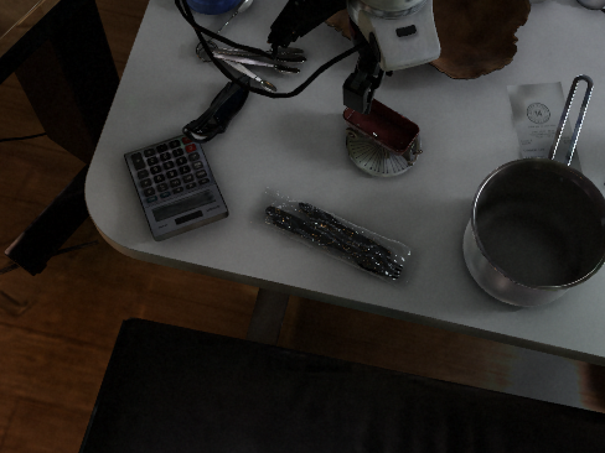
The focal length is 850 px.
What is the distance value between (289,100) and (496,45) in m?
0.303

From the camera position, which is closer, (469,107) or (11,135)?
(469,107)

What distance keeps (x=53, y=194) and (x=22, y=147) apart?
145 millimetres

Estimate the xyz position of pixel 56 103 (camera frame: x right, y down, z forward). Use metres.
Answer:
(-0.460, -0.231, 1.596)

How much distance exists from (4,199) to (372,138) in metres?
1.111

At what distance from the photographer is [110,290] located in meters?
1.848

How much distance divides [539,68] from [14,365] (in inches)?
47.95

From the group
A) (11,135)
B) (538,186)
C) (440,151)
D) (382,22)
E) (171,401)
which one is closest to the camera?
(382,22)

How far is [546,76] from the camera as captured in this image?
1.212 meters

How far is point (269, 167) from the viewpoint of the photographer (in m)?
1.150

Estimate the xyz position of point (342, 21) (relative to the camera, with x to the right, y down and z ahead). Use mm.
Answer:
(57, -287, 1184)

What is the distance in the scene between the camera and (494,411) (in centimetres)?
124.1

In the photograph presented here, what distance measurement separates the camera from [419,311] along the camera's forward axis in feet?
3.532

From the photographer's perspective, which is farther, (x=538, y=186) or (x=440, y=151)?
(x=440, y=151)

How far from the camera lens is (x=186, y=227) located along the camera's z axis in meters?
1.083

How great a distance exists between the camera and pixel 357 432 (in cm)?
122.7

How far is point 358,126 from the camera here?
1117mm
